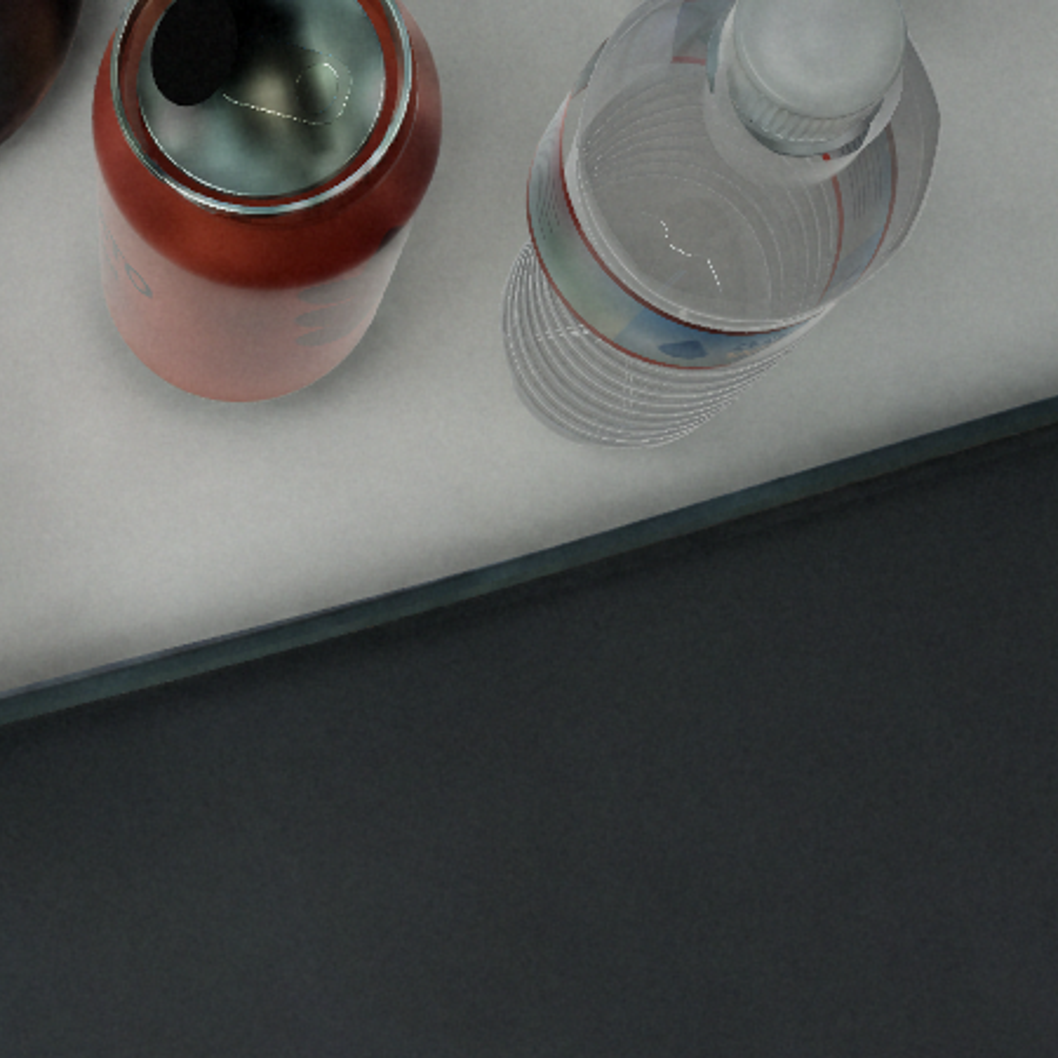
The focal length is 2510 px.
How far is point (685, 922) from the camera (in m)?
0.55
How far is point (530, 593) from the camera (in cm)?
56.2
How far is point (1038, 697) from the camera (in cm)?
56.1
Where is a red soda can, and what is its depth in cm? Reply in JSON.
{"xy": [297, 104], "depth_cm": 45.4}
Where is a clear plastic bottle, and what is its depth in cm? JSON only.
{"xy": [675, 203], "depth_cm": 40.9}
